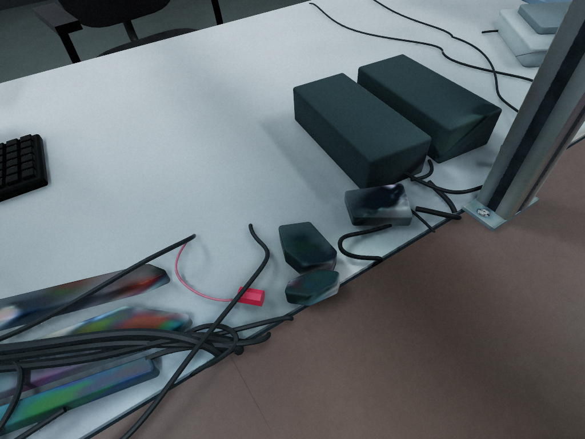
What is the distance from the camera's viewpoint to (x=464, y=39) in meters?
0.700

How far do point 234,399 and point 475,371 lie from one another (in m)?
0.197

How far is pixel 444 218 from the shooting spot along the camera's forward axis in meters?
0.384

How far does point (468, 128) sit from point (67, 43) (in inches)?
50.79

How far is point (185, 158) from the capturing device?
0.487 m

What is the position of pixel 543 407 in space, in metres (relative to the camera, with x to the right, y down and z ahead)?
(0.190, 0.142, 0.254)

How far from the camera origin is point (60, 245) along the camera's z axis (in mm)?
391

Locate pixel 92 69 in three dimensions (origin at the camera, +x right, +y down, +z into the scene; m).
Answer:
(-0.422, -0.317, 0.708)

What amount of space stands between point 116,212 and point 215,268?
16.6cm

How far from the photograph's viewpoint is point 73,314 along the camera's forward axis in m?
0.331

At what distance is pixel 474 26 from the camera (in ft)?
2.436

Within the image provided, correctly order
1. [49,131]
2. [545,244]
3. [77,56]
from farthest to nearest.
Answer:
[77,56]
[49,131]
[545,244]

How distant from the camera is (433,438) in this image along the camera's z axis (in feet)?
0.805

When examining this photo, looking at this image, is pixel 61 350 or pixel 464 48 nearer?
pixel 61 350

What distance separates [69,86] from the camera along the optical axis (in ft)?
2.175

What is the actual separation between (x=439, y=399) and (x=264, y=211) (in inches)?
10.12

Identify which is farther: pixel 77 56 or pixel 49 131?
pixel 77 56
